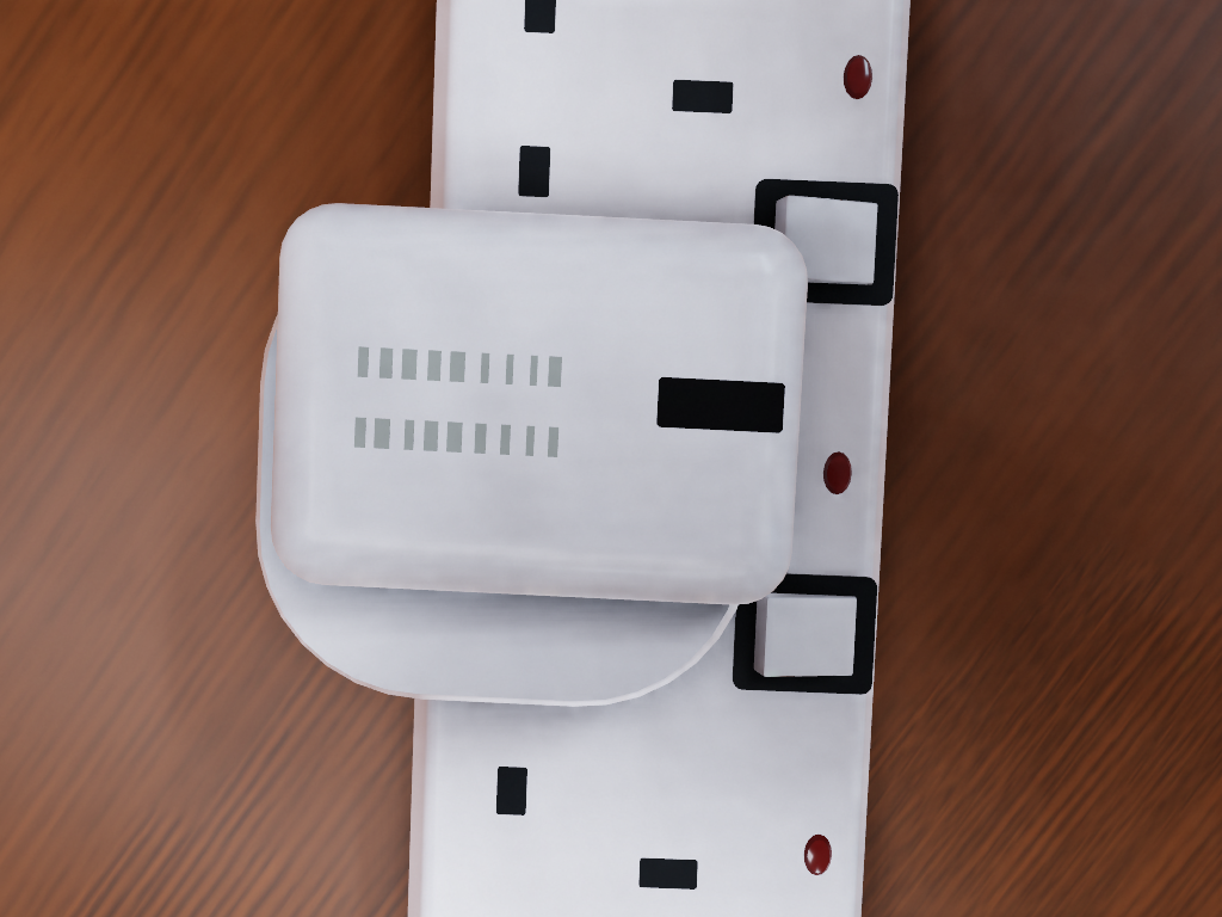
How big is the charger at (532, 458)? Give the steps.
Physical size ≈ 5.6 cm
Edges: (257, 444), (797, 472)
Size in the image = sqrt((797 - 257)^2 + (472 - 444)^2) = 541 px
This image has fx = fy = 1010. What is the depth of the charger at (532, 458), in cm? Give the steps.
Depth = focal length * physical size / size in the image = 1010 * 5.6 / 541 = 10.5 cm
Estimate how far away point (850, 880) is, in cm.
14.3
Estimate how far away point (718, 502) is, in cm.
10.1
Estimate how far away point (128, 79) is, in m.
0.165
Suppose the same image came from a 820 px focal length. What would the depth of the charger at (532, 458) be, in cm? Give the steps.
Depth = focal length * physical size / size in the image = 820 * 5.6 / 541 = 8.5 cm
